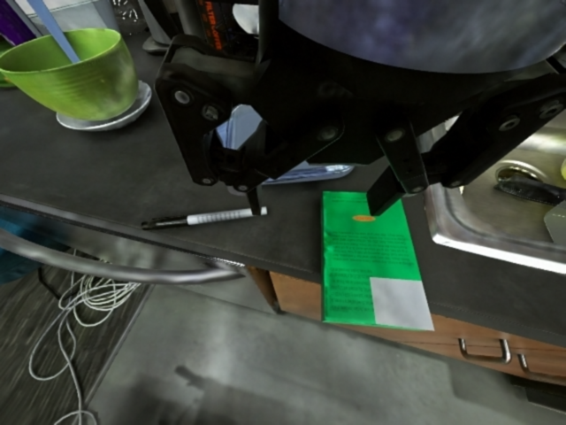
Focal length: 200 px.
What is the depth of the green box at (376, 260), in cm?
17.7
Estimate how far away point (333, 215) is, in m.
0.206
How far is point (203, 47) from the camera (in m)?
0.071
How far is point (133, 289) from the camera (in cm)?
101.2
